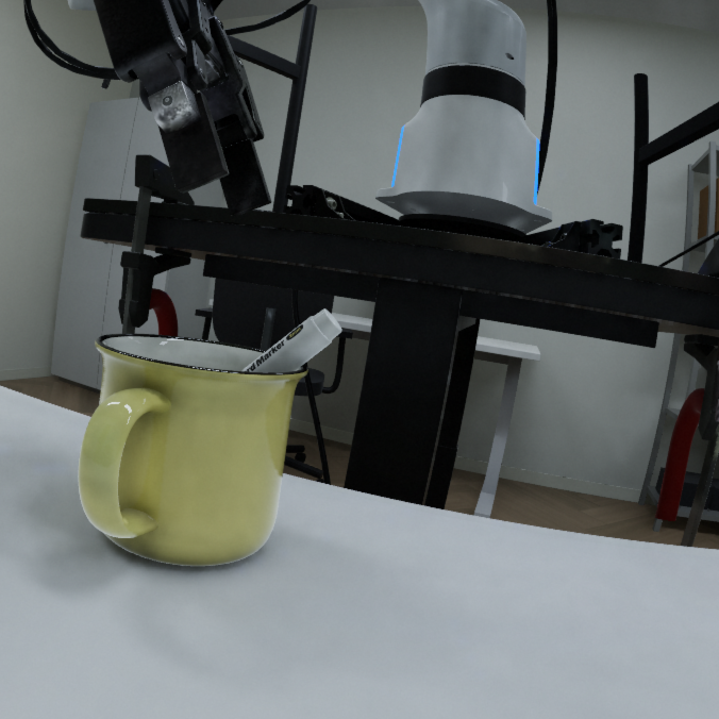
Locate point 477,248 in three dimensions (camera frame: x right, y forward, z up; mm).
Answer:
(88, 397, 80)

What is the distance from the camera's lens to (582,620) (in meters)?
0.21

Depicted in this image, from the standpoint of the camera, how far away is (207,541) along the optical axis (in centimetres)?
21.1

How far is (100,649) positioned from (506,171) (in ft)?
1.62

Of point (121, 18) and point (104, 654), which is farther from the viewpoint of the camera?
point (121, 18)

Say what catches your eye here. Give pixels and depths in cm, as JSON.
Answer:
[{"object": "yellow cup", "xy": [176, 430], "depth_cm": 20.1}, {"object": "white pen", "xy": [316, 328], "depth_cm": 23.3}]

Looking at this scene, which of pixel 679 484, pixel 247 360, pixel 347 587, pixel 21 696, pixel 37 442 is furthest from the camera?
pixel 679 484

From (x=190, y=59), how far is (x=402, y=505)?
0.897 ft

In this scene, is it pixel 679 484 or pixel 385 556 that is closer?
pixel 385 556

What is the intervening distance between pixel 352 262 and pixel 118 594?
1.006ft

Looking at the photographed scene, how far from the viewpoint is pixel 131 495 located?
20.4 cm

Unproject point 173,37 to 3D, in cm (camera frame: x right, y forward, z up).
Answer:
(-6.5, 16.7, 11.6)

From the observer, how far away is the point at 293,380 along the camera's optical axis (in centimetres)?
22.6

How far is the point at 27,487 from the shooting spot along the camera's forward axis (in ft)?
0.80

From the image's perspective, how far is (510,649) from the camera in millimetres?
190

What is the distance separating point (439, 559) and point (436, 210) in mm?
430

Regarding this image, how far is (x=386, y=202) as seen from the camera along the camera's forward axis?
0.59 metres

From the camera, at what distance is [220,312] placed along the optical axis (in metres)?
2.07
